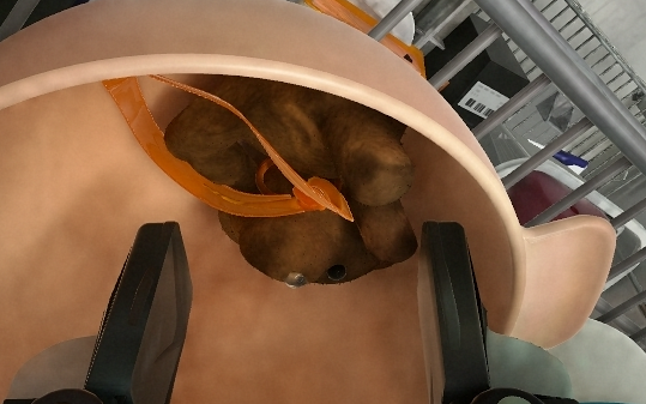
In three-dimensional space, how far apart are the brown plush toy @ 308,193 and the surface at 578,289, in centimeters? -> 6.0 cm
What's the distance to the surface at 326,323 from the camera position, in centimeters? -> 17.8 cm
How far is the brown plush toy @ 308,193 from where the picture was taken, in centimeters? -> 10.8 cm
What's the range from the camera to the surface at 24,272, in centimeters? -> 15.5 cm
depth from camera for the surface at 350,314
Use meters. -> 0.175 m
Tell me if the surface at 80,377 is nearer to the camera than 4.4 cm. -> no
